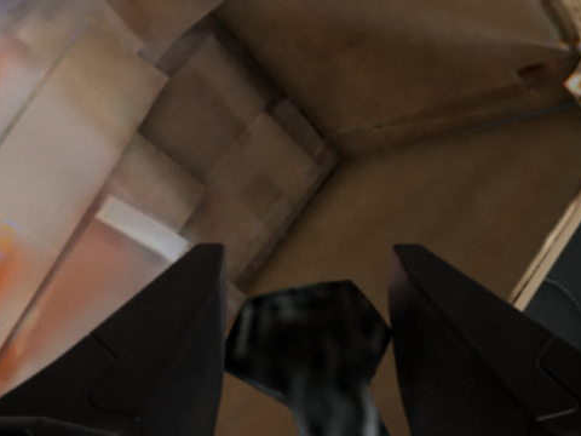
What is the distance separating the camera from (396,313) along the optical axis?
0.382 feet

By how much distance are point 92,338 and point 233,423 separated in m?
0.230

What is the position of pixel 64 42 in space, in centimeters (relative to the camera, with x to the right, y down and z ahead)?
(-10.5, -8.2, 38.4)

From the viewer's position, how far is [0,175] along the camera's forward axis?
13.97 inches

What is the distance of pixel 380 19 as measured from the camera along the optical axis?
1.149ft

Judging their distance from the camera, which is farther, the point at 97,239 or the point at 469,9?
the point at 97,239

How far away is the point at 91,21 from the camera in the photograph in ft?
1.286

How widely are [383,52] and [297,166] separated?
0.092m

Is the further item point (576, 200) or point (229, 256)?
point (229, 256)

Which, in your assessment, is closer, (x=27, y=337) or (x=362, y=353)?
(x=362, y=353)

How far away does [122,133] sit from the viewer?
383 mm

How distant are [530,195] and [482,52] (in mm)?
70

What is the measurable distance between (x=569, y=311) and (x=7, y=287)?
0.345 metres

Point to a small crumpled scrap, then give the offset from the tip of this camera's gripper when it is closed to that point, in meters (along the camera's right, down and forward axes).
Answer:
(268, 351), offset (-0.004, 0.011, -0.003)

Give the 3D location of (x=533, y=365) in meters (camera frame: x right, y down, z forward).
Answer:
(0.024, 0.015, 0.083)

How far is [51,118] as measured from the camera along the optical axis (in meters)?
0.370

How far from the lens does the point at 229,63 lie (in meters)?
0.431

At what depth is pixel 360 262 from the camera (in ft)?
1.108
